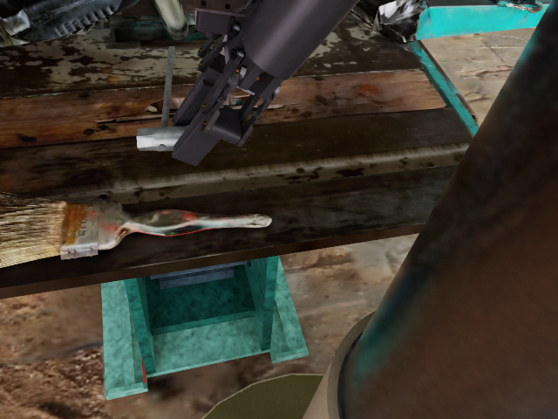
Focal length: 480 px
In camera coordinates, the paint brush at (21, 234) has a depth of 379 millimetres.
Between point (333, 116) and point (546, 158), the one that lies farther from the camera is point (333, 116).
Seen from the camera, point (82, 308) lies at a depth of 1341 millimetres.
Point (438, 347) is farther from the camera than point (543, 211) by 61 millimetres.
